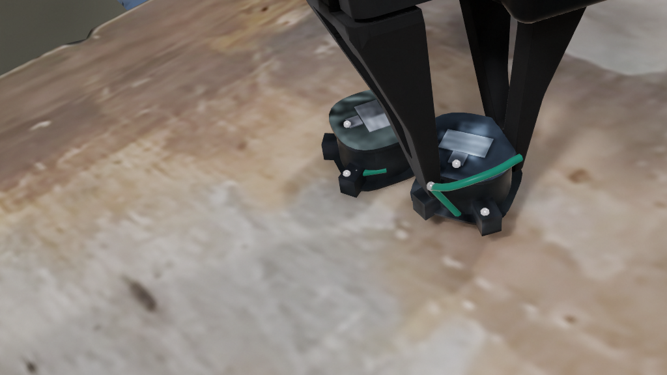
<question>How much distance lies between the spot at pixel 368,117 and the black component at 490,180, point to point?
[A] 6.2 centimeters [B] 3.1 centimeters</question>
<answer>A</answer>
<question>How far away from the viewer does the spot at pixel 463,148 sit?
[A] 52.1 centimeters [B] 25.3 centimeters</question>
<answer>B</answer>
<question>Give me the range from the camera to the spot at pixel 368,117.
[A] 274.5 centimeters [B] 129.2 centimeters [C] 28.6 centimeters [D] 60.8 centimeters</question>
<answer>C</answer>
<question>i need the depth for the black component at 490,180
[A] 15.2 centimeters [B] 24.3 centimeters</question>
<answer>B</answer>
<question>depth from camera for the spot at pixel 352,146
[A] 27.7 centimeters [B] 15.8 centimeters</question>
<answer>A</answer>
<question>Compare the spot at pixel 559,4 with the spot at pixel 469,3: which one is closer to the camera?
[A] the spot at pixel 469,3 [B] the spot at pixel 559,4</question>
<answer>B</answer>
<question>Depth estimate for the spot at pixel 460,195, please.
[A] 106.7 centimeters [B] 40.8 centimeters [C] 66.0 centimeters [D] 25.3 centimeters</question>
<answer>D</answer>
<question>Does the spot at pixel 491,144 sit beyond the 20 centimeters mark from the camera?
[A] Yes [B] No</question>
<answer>A</answer>
